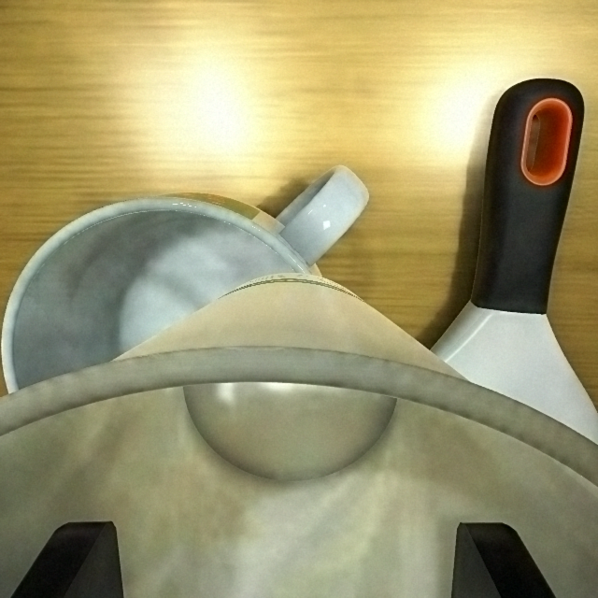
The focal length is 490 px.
The image puts pixel (x=561, y=69) at a depth of 227 mm.
The image puts pixel (x=321, y=333) at a depth of 49 mm.
A string stretched from pixel (x=561, y=69) to pixel (x=274, y=305) would measure 230 mm.
